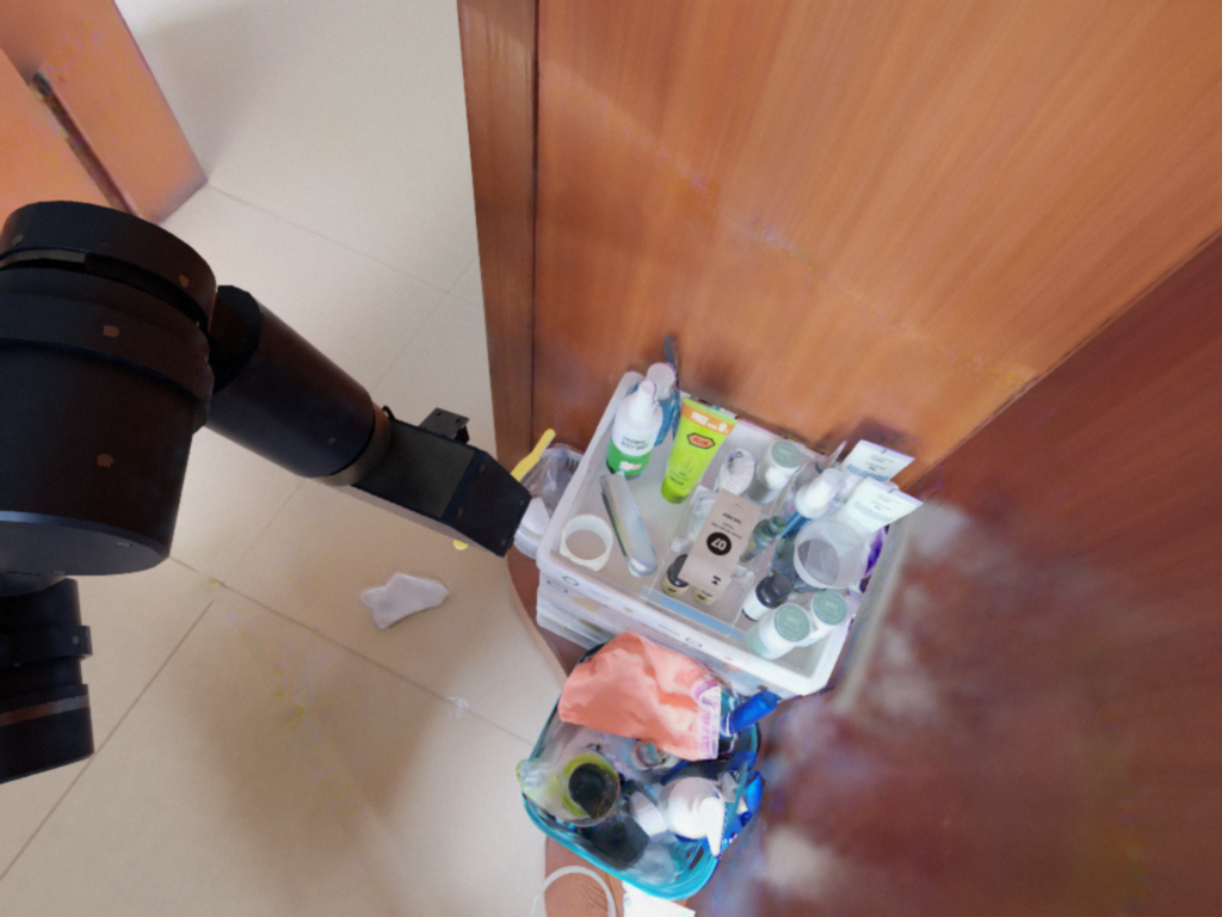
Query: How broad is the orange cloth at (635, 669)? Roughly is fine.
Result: approximately 9 cm
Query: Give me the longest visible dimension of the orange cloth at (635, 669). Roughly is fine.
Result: approximately 14 cm
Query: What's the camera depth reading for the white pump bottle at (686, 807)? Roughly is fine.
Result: approximately 59 cm
